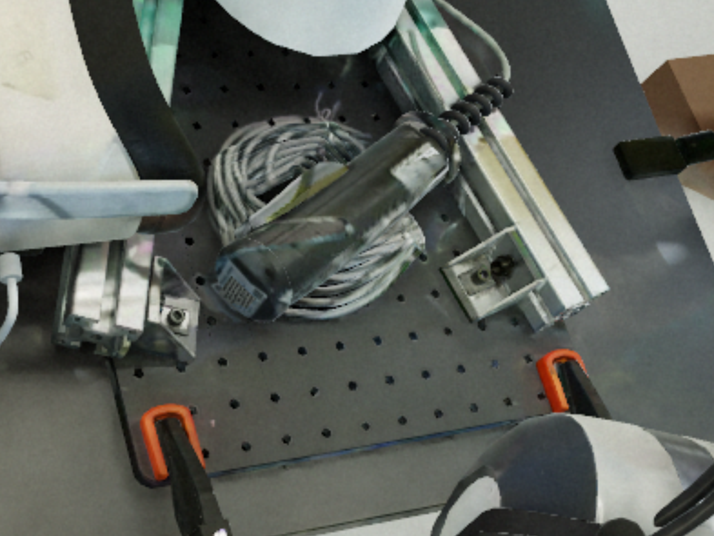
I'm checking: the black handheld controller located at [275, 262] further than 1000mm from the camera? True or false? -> false
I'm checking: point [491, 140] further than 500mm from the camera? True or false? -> true
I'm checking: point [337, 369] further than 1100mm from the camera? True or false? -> false
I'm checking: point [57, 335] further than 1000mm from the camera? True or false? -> false
